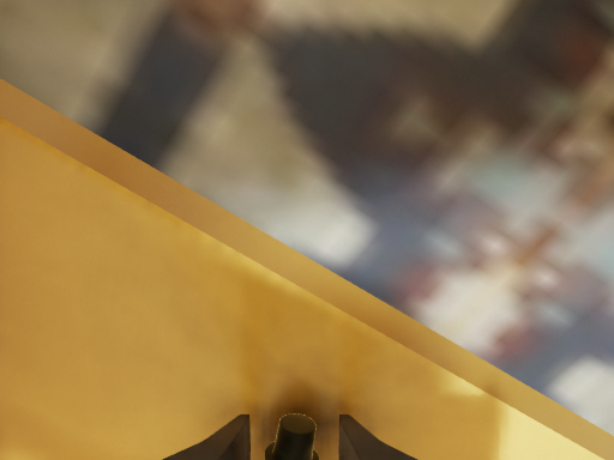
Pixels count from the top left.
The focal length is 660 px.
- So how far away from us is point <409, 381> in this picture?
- roughly 182 mm
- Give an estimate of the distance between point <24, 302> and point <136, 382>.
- roughly 37 mm
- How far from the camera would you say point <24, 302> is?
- roughly 173 mm
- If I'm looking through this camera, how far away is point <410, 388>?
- roughly 183 mm
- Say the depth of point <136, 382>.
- roughly 186 mm
